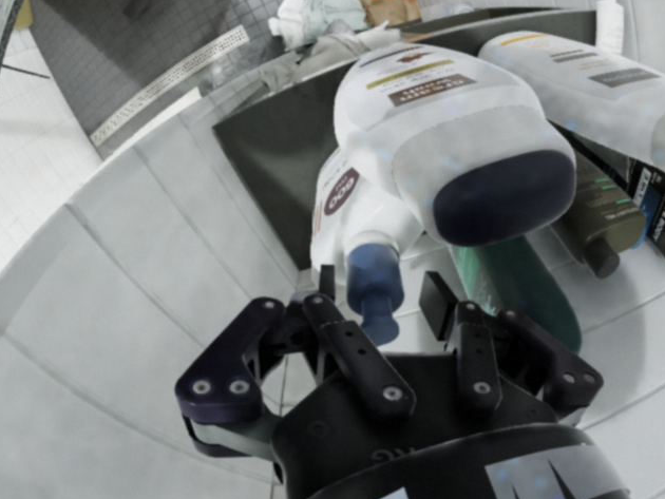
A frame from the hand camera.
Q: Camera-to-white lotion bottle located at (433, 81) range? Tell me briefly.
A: Depth: 13.0 cm.
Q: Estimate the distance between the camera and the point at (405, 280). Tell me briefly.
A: Around 31.9 cm.
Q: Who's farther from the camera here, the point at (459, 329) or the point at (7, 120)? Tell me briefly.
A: The point at (7, 120).
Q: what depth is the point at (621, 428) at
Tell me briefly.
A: About 12.6 cm from the camera.
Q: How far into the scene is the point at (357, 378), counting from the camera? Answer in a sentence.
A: It's about 7.7 cm away.
